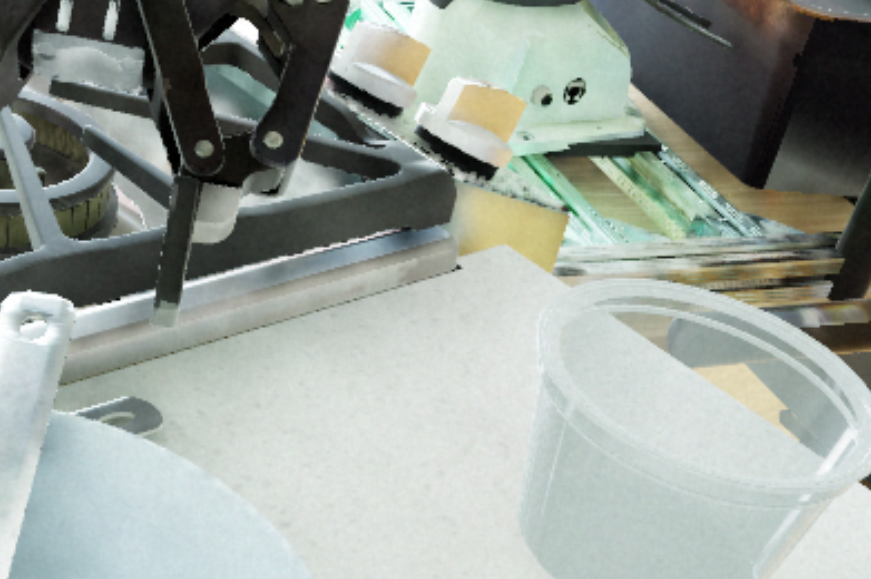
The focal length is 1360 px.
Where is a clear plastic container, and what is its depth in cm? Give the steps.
Position in the image: (658, 515)
Edge pixels: (528, 439), (863, 476)
Size in pixels = √((863 − 528)² + (476 − 439)²) = 337 px
Real size ≈ 10.2 cm
Distance = focal length × real size / size in pixels = 1360 × 10.2 / 337 = 41.2 cm
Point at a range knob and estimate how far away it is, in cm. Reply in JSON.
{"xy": [473, 128], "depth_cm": 65.7}
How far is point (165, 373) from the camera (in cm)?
50.5
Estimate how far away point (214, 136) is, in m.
0.371
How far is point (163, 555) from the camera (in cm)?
36.8
